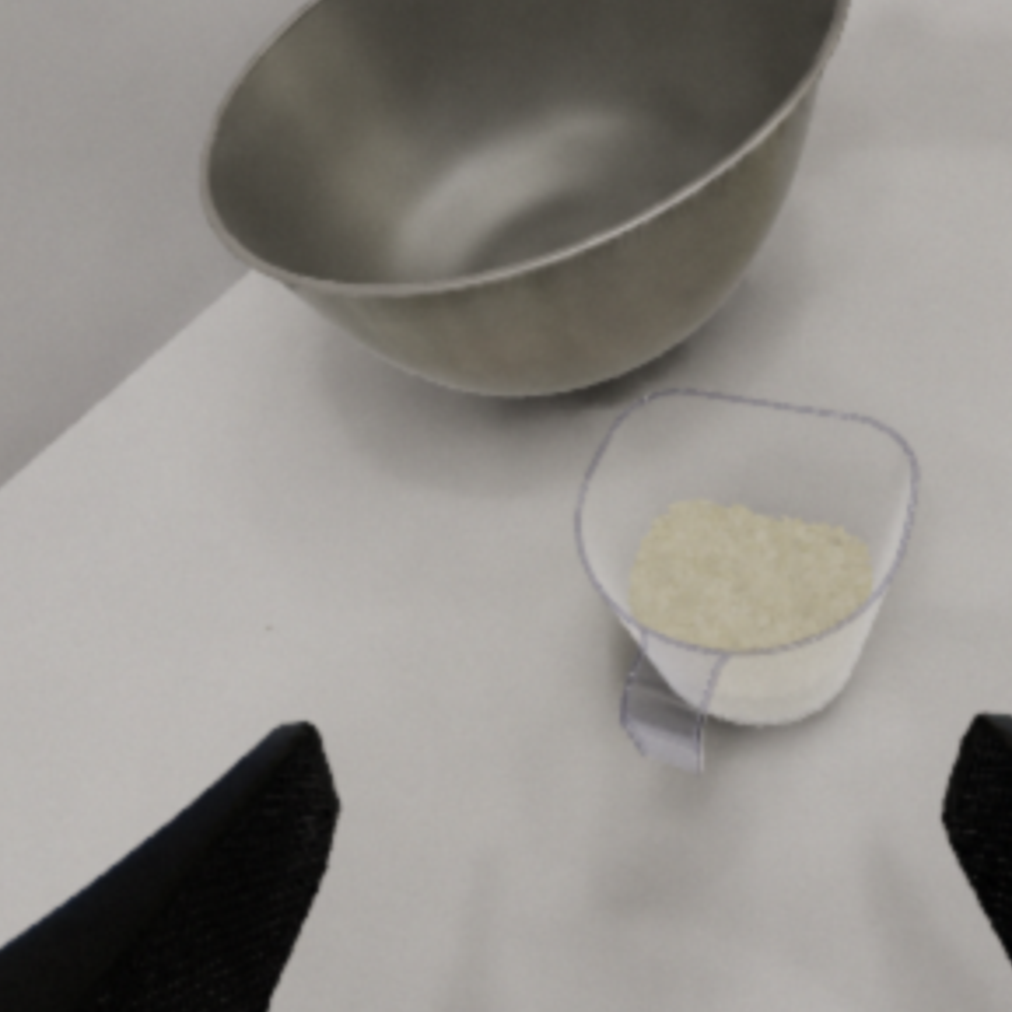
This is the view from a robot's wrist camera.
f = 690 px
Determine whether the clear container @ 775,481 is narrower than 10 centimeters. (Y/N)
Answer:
Y
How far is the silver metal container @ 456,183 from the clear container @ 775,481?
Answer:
approx. 25 centimeters
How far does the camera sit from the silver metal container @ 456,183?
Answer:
approx. 32 centimeters
